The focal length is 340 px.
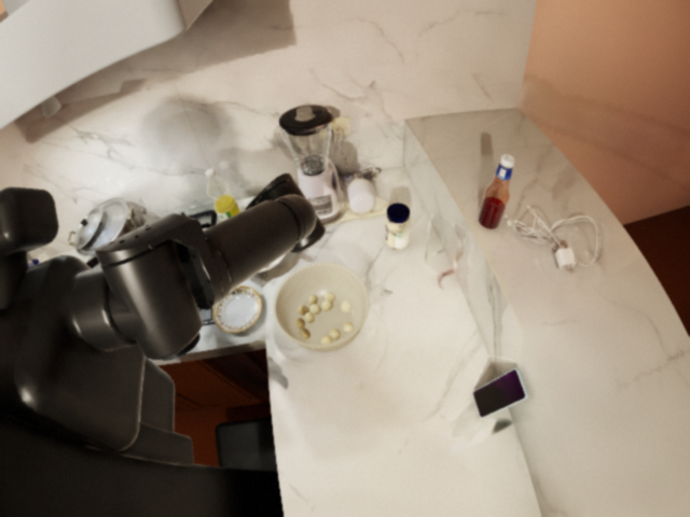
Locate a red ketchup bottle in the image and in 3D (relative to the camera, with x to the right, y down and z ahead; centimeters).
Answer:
(492, 208), at (33.9, -11.6, 72.7)

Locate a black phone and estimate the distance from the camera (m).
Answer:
(500, 399), 0.671 m

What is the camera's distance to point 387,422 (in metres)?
0.74

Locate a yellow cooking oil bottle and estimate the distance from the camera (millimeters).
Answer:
(224, 212), 1068 millimeters

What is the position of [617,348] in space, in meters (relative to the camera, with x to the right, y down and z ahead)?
(0.603, 0.199, 0.564)

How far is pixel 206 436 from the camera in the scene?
154.3 cm

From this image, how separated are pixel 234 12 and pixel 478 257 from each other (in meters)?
0.91

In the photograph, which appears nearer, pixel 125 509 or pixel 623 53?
pixel 125 509

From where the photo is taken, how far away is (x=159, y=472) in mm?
419

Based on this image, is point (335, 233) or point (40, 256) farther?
point (40, 256)

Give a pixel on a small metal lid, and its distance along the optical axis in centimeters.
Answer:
[85, 235], 94.8 centimeters

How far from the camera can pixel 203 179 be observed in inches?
44.37

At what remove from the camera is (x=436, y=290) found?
945mm

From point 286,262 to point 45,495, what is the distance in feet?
2.95

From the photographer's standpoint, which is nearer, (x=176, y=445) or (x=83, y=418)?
(x=83, y=418)

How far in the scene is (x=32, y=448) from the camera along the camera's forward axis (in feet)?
0.68

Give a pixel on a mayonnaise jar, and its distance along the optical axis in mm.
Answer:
[399,235], 977 mm

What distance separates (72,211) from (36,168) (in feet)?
0.82

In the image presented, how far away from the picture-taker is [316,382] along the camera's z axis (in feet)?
2.69

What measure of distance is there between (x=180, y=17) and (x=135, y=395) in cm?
47.2

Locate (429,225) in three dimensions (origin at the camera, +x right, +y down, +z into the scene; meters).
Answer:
(0.277, -0.108, 1.085)

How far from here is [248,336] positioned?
0.91 metres
